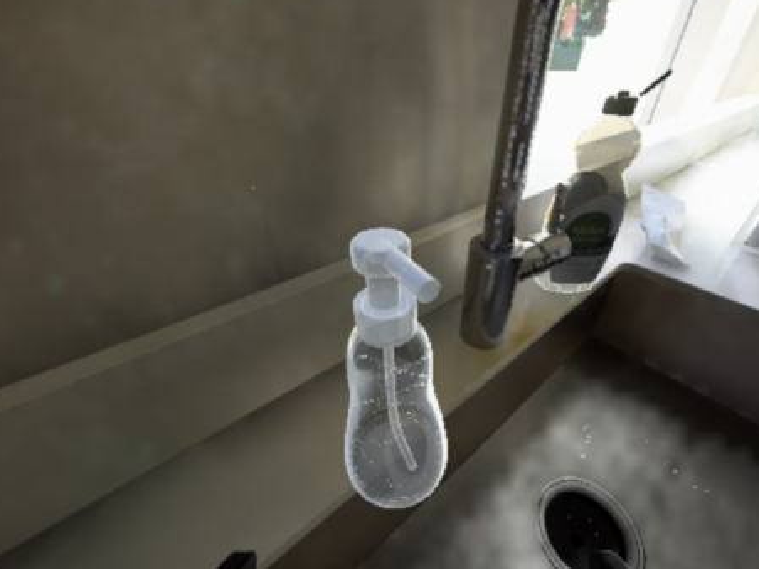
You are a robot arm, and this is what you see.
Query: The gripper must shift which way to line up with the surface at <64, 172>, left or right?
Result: Left.
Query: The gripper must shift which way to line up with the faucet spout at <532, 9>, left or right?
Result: Right.
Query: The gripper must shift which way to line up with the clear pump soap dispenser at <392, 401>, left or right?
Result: Left.
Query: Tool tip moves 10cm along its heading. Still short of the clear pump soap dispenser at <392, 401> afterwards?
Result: No.
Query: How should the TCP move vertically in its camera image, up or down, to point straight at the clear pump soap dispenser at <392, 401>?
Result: Up.
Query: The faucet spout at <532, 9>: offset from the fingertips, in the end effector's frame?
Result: Right: 6.7cm; up: 25.4cm; forward: 6.8cm.
